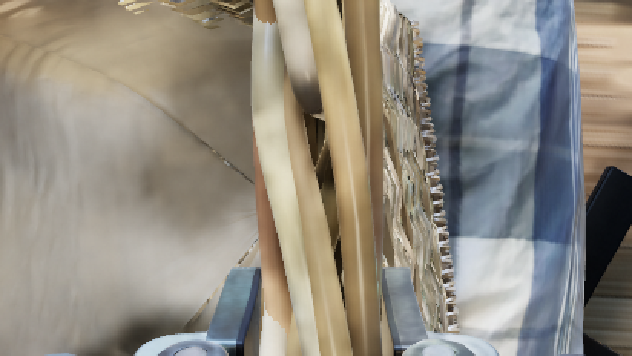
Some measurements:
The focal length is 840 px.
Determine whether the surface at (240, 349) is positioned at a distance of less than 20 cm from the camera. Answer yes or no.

yes

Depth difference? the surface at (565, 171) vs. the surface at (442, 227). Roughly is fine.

roughly 10 cm

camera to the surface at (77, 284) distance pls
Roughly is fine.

roughly 59 cm

